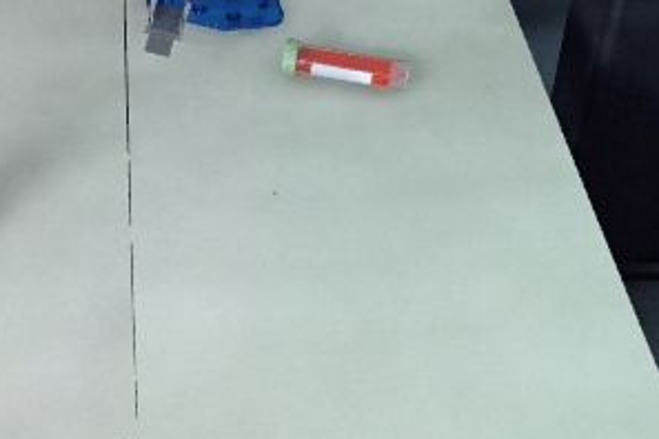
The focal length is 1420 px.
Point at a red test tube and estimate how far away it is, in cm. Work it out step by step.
Position in the image: (367, 74)
Opposite edges: (297, 57), (408, 76)
Apparent size = √((408 − 297)² + (76 − 57)²) = 113 px
True size ≈ 10.5 cm
Depth = focal length × true size ÷ apparent size = 1420 × 10.5 ÷ 113 = 131.9 cm
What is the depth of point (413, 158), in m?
1.264
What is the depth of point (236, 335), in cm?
109.0
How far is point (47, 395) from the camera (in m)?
1.037
